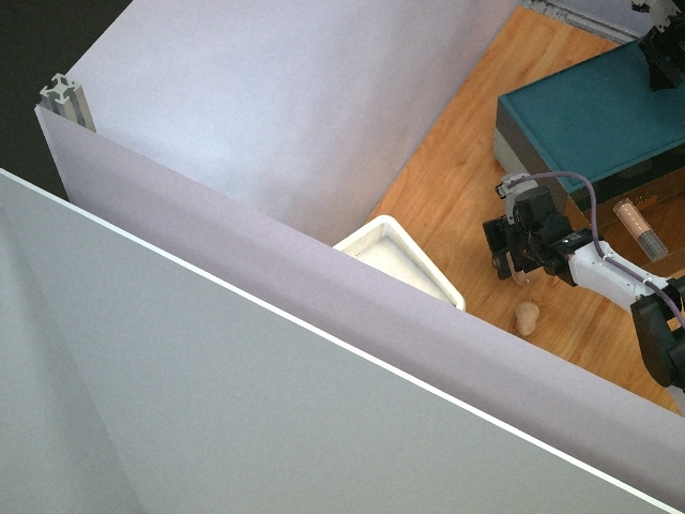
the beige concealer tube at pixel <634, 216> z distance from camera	7.0 feet
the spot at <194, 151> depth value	5.4 feet
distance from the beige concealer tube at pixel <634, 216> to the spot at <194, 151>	2.8 feet
